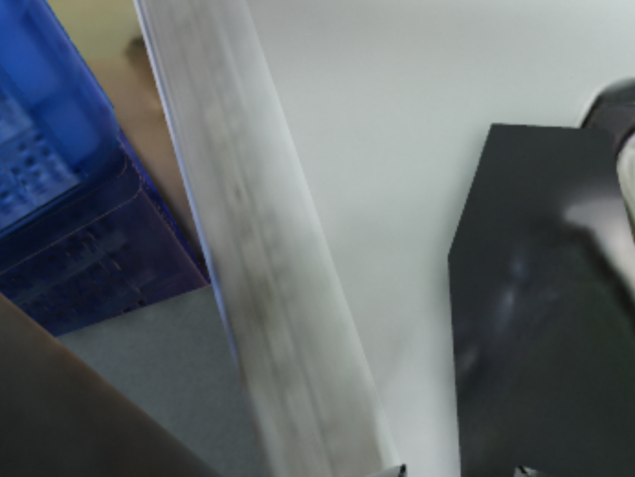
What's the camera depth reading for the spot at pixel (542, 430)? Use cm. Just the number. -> 26.4
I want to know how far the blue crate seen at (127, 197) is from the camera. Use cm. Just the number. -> 88.8
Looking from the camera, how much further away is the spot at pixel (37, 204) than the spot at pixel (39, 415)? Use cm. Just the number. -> 60.2
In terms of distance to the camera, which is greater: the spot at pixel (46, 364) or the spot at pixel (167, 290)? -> spot at pixel (167, 290)
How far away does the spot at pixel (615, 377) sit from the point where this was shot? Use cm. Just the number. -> 26.7
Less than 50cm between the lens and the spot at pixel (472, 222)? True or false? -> True.
